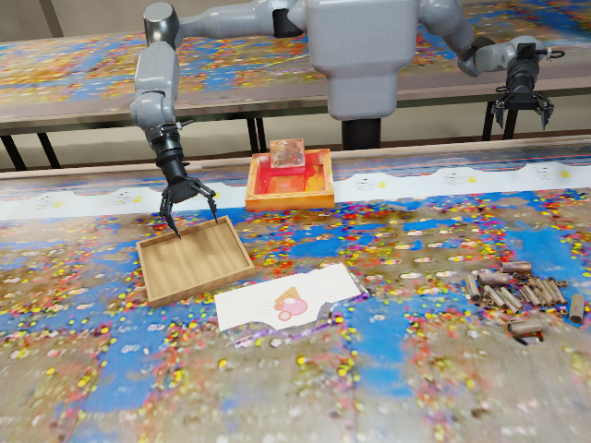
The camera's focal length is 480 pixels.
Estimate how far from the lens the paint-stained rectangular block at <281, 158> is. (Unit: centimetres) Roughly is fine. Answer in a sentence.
Along the camera's viewing axis, the paint-stained rectangular block at <281, 158> is 145 cm out.

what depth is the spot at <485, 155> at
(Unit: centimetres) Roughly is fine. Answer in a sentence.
The camera is separated from the spot at <485, 155> by 145 cm.

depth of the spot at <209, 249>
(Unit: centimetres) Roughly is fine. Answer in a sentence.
From the viewpoint of this photo, the spot at <209, 249> is 119 cm away.

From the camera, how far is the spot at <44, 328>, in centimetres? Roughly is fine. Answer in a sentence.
The image puts the spot at <44, 328> at a depth of 103 cm.

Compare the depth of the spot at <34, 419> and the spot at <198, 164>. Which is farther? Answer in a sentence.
In this photo, of the spot at <34, 419> and the spot at <198, 164>, the more distant one is the spot at <198, 164>.

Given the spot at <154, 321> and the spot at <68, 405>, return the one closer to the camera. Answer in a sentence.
Comparing the spot at <154, 321> and the spot at <68, 405>, the smaller distance from the camera belongs to the spot at <68, 405>.

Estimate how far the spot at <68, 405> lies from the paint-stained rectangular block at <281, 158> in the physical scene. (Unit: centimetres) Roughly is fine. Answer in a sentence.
Going straight from the paint-stained rectangular block at <281, 158> to the spot at <68, 405> covers 86 cm.

